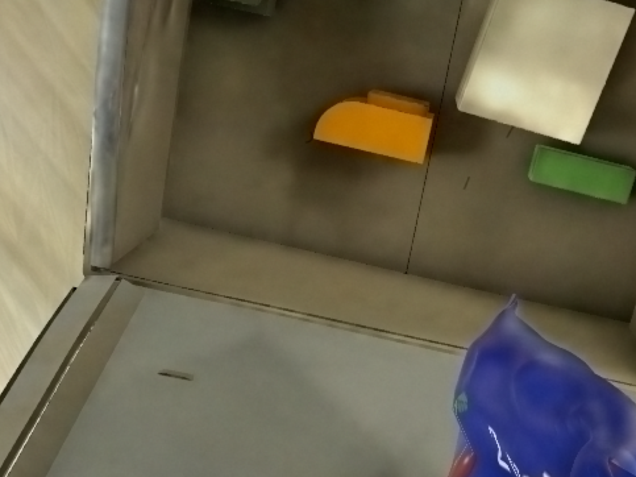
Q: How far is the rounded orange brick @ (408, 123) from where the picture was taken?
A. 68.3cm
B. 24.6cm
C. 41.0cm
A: C. 41.0cm
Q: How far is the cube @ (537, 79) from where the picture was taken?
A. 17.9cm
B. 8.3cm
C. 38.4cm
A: C. 38.4cm
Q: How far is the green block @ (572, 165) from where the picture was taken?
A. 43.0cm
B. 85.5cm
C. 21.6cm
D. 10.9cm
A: A. 43.0cm
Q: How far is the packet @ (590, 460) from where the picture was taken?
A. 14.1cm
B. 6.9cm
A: A. 14.1cm
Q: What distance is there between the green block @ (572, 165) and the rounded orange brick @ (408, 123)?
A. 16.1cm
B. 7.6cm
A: B. 7.6cm
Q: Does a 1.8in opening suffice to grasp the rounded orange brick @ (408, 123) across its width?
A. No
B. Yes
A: B. Yes
